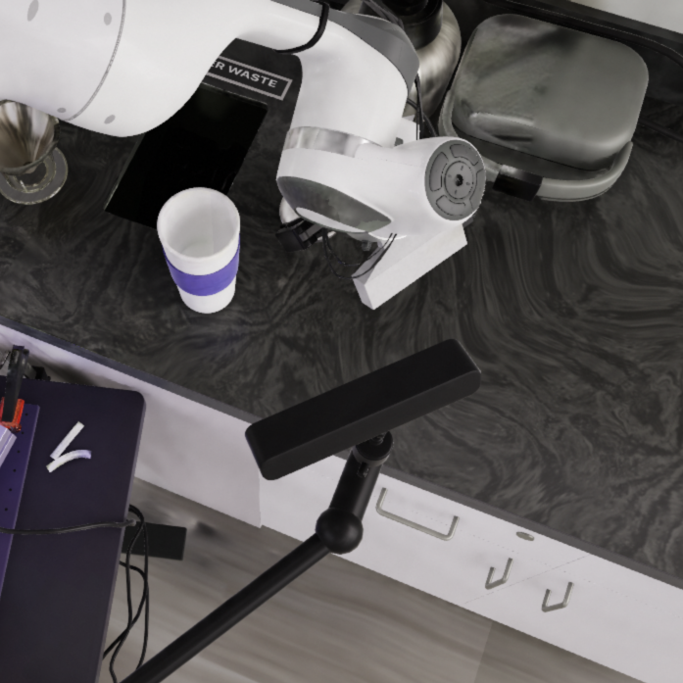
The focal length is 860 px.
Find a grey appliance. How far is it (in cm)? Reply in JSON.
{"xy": [532, 110], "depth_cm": 101.7}
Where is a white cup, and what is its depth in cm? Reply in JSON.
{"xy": [209, 236], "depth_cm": 100.3}
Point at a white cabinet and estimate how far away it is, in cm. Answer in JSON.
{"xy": [566, 611], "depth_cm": 133.8}
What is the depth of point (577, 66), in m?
1.030
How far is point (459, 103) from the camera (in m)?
1.042
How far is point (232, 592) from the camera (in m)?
1.771
